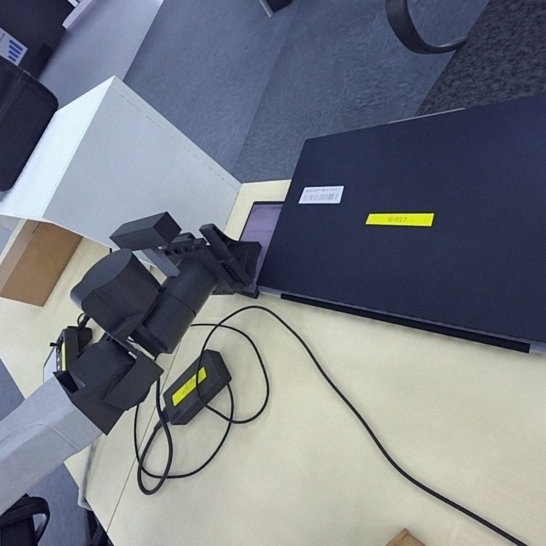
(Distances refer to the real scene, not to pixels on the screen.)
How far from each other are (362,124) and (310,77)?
61.0cm

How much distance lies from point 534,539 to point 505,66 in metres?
0.824

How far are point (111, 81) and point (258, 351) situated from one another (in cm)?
40.0

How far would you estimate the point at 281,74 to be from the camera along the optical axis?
79.17 inches

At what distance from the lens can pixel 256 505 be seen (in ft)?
1.160

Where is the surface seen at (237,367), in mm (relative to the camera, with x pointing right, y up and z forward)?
(-51, -133, 440)

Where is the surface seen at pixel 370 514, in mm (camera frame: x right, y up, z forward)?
(90, -223, 288)

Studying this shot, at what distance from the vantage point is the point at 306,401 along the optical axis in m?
0.362

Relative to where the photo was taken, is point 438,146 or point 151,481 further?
point 151,481

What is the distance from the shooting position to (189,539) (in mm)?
387

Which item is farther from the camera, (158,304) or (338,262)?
(338,262)

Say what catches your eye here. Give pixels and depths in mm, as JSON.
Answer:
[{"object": "black power adapter", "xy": [179, 399], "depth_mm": 441}]

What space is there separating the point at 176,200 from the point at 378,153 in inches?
11.96

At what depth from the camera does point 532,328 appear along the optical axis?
9.80 inches

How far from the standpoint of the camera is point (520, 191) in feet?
0.946

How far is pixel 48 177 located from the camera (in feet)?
1.363

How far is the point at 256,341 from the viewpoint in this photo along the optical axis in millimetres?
436

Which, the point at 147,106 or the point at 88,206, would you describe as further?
the point at 147,106
